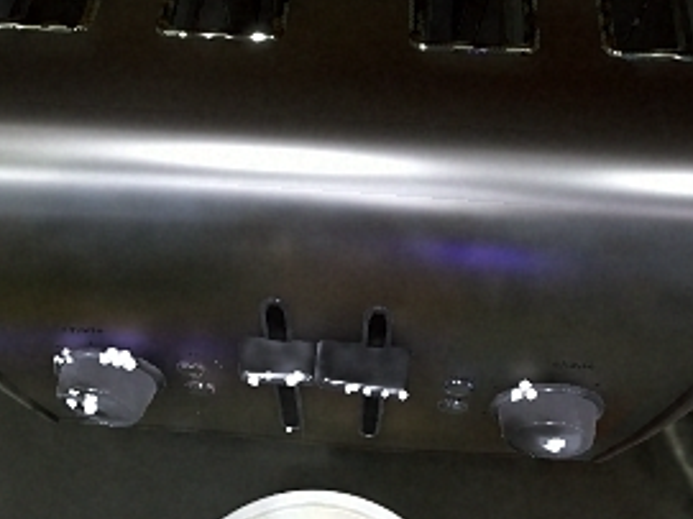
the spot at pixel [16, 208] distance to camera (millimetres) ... 192
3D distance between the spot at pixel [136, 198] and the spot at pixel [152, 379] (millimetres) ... 89
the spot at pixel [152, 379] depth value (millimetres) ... 250
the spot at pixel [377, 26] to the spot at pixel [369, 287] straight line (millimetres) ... 77
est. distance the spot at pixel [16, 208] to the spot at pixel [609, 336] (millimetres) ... 184
